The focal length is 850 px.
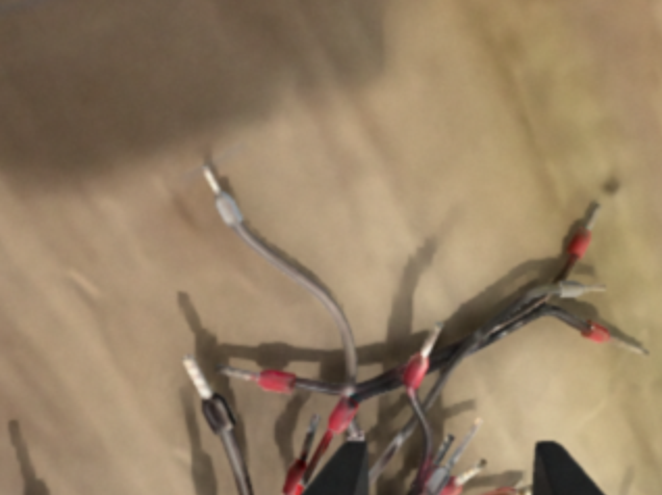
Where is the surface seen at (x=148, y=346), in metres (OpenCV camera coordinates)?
(-0.033, 0.018, 0.169)

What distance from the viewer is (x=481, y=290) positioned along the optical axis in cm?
18.9

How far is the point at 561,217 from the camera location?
0.633 feet

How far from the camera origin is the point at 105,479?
6.67 inches

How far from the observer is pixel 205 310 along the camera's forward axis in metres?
0.171

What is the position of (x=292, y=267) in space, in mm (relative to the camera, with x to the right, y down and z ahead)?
(-7, 3, 173)

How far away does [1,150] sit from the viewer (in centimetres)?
15.8

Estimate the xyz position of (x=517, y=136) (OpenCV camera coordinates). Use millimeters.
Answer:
(43, -26, 188)

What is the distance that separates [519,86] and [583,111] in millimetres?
18

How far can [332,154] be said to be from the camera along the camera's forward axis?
176mm

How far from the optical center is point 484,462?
16.9 cm

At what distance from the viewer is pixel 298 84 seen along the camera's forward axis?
6.77 inches

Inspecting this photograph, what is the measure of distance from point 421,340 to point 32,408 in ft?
0.248

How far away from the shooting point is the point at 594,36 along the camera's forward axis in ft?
0.627
